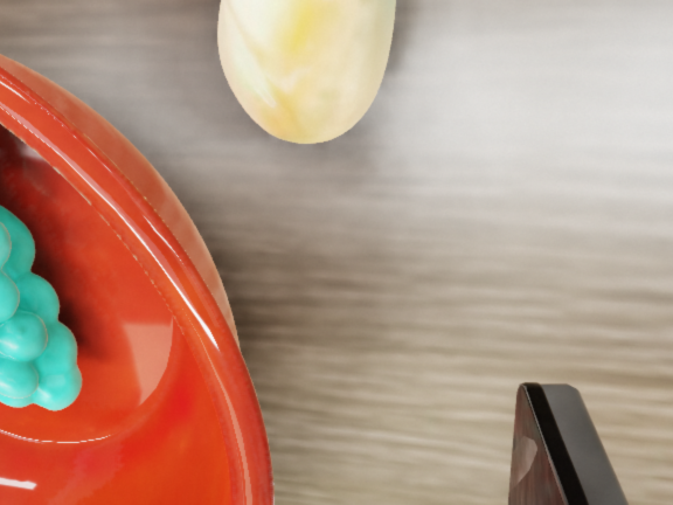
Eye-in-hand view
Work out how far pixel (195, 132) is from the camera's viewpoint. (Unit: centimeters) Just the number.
18.7
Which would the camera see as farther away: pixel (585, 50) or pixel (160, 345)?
pixel (160, 345)
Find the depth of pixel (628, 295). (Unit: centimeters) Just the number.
17.9
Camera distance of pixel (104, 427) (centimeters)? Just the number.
22.5
